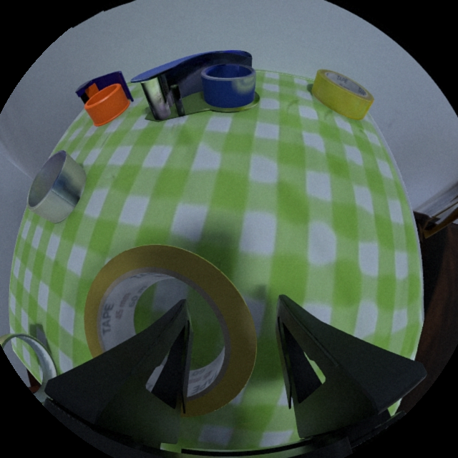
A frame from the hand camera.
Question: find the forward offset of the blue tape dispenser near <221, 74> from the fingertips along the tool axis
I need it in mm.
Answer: approx. 185 mm

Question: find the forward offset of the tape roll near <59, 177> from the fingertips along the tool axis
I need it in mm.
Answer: approx. 63 mm

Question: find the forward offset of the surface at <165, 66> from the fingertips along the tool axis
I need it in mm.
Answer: approx. 134 mm

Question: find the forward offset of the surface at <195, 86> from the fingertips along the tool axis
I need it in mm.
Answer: approx. 196 mm

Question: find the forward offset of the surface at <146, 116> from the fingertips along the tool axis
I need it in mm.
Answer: approx. 173 mm

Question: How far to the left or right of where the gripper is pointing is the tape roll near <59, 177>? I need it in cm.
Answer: 17.9 cm to the left

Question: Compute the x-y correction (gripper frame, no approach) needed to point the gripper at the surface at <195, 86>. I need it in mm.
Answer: 49 mm to the left, then 201 mm up

